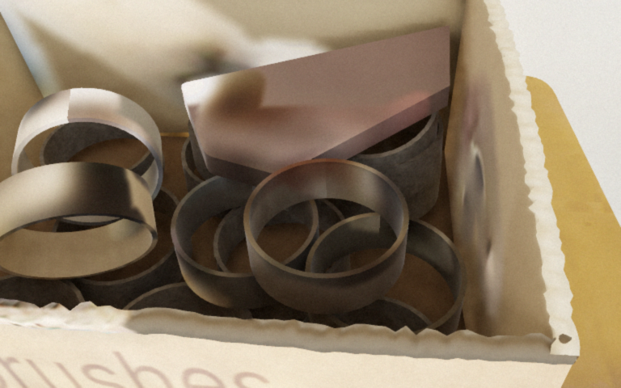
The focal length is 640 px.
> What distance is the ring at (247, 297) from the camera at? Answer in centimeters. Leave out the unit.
33.9
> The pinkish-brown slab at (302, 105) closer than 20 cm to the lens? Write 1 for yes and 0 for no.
0
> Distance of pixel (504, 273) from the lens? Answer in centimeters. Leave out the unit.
29.0
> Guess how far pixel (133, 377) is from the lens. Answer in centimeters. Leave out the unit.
23.3
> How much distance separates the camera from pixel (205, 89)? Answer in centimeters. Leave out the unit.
40.2
